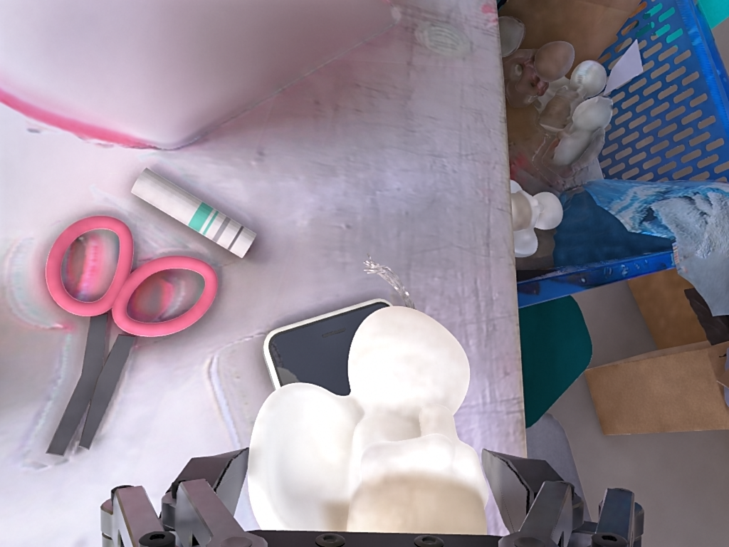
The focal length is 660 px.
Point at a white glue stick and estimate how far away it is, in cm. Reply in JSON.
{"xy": [218, 230], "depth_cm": 34.6}
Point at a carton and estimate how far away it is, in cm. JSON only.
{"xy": [687, 403], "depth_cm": 114.0}
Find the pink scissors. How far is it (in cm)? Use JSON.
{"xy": [89, 387], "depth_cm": 31.3}
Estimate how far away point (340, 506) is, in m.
0.221
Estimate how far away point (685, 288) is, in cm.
133.9
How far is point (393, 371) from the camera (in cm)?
23.0
